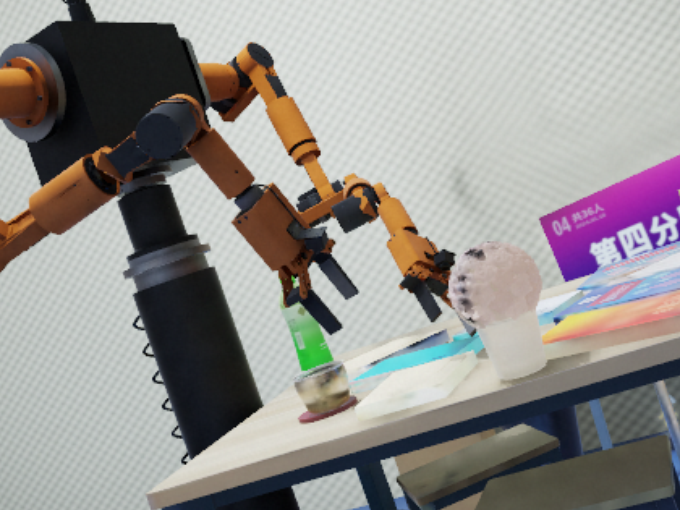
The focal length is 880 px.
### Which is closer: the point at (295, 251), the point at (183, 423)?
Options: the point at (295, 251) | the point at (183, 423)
the point at (295, 251)

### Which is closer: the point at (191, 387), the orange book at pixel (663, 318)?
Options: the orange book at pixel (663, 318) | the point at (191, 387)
the orange book at pixel (663, 318)

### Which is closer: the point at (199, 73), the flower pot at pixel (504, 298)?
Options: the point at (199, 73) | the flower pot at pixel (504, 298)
the flower pot at pixel (504, 298)

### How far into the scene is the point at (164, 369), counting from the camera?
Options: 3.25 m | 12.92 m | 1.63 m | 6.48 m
1.63 m

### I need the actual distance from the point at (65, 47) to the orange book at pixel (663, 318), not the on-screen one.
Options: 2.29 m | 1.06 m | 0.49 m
1.06 m

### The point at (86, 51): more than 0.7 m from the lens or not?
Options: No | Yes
Yes

